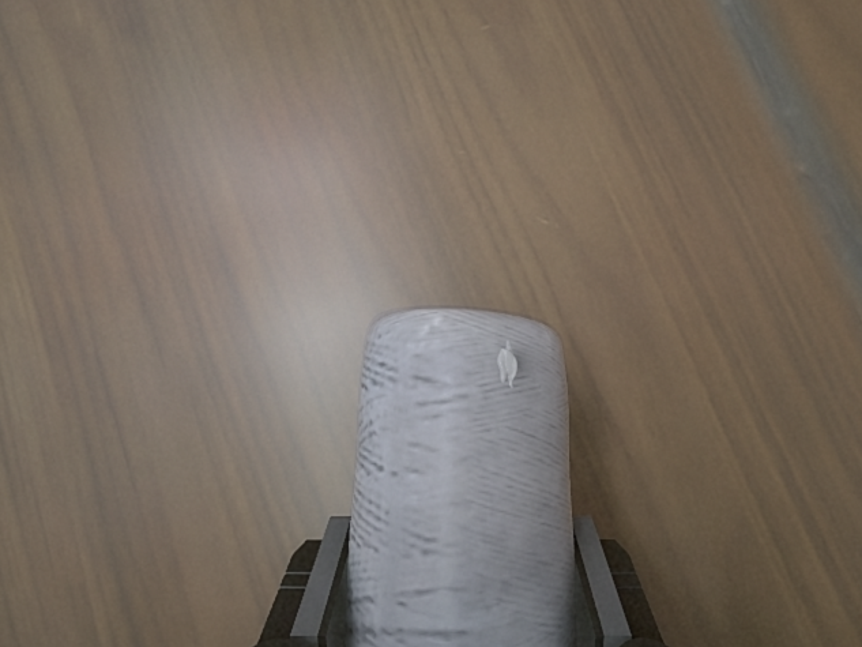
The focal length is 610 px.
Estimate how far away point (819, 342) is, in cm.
22.0
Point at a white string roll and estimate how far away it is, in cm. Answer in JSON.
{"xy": [441, 402], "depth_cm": 12.1}
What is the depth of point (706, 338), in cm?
22.1
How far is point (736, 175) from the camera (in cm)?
23.0
